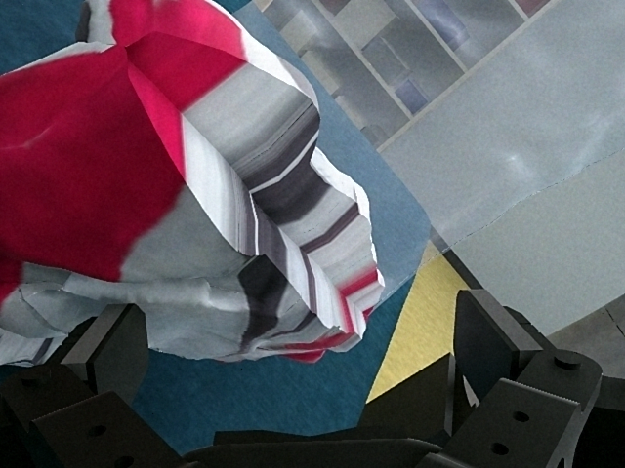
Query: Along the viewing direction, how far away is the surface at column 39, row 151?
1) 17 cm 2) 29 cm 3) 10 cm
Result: 3) 10 cm
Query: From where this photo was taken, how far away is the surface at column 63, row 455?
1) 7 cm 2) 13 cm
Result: 1) 7 cm
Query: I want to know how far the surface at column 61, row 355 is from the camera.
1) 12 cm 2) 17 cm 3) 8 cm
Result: 1) 12 cm
